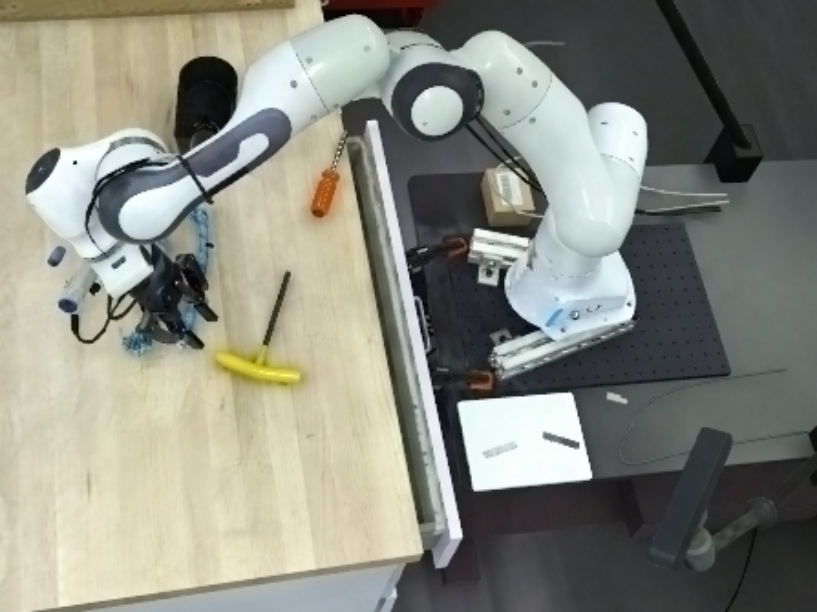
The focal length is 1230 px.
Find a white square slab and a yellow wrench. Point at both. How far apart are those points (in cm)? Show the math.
White square slab: at (545, 443), depth ≈ 197.2 cm
Yellow wrench: at (289, 379), depth ≈ 180.8 cm
Offset across the image ≈ 41.2 cm
Depth offset = 197.2 − 180.8 = 16.4 cm
Distance = √(offset across the image² + depth offset²) = √(41.2² + 16.4²) = 44.3 cm
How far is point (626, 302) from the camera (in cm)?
206.8
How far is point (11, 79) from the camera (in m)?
2.04
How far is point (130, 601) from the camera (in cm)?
163.6
